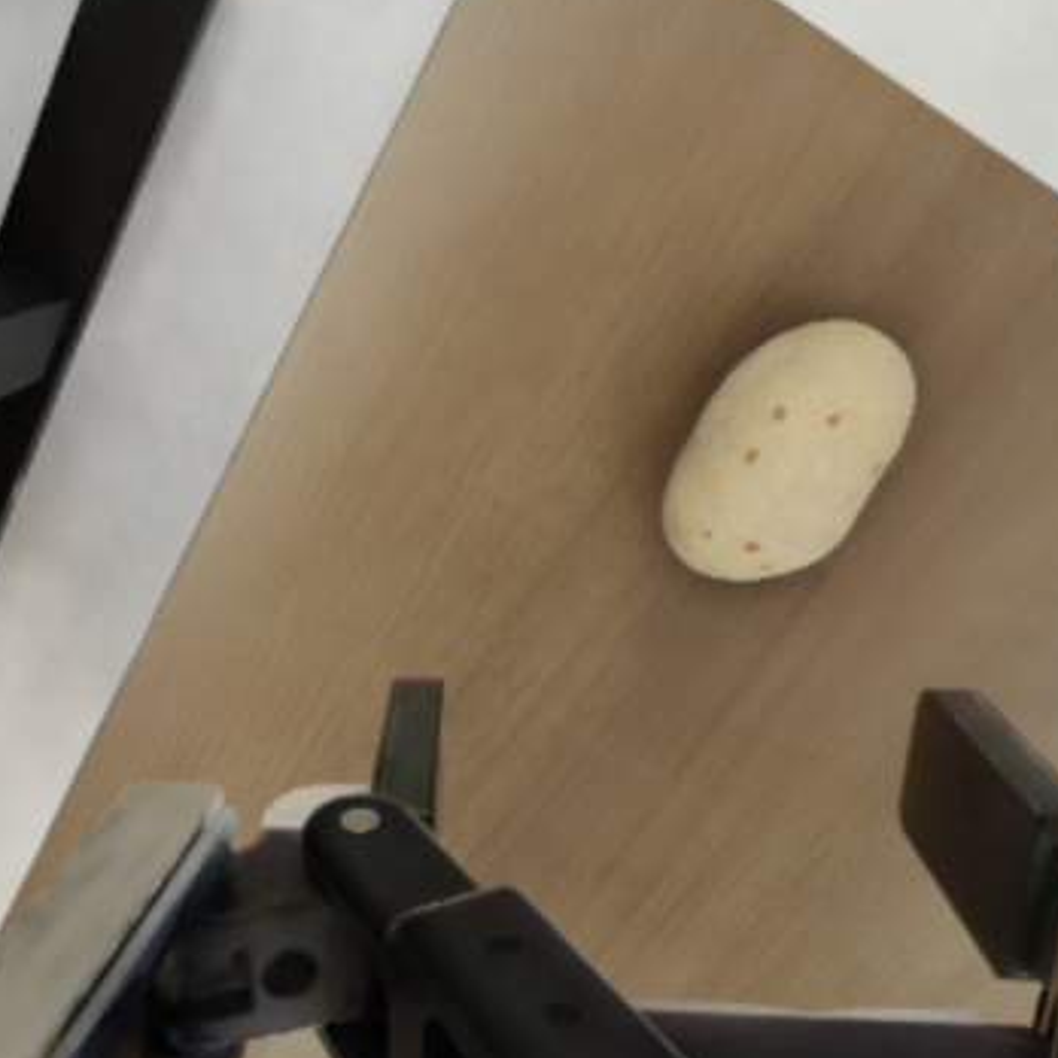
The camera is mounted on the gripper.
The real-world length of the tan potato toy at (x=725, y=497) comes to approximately 60 mm.
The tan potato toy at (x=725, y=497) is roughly 40 mm across.
